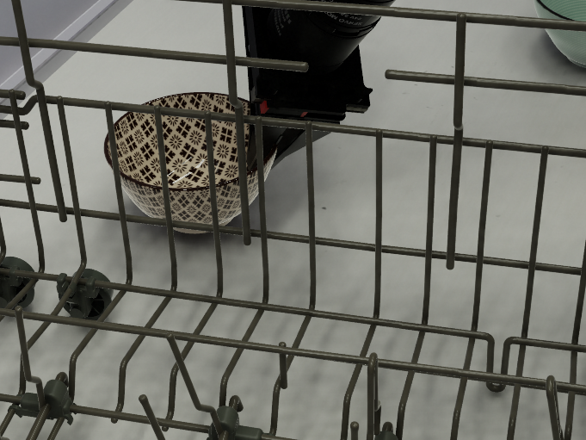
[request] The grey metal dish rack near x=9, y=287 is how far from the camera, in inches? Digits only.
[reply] 32.7
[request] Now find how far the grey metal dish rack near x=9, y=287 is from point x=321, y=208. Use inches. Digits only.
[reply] 9.1
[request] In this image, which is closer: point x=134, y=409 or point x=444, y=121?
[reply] point x=134, y=409
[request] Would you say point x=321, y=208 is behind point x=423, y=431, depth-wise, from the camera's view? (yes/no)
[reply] yes
